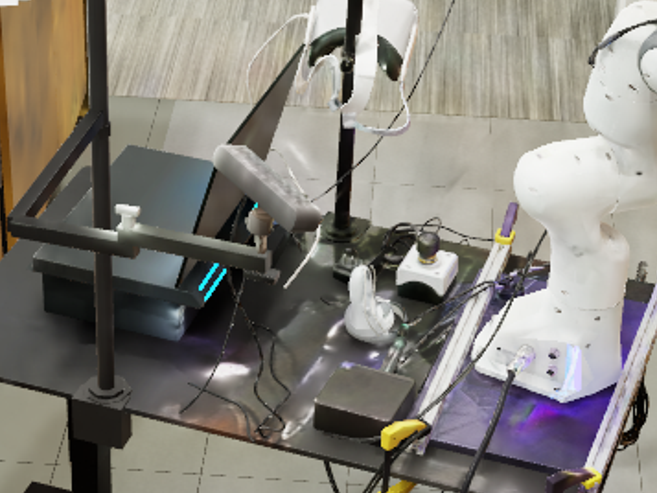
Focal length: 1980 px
Q1. What is the distance between the camera and the spot at (479, 304)?
A1. 3.05 m.

Q2. depth from camera for the white emergency stop box seen at (433, 276)
A2. 3.09 m.

Q3. The white emergency stop box seen at (433, 276) to the spot at (113, 171), how far?
A3. 0.55 m.

Q4. quick check: the spot at (389, 363) or the spot at (81, 181) closer to cam?
A4. The spot at (389, 363).

Q5. I'd like the distance from the camera to the spot at (438, 275).
A5. 3.09 m.

Q6. How far is the spot at (113, 171) from me, looking through this camera?
A6. 3.20 m.

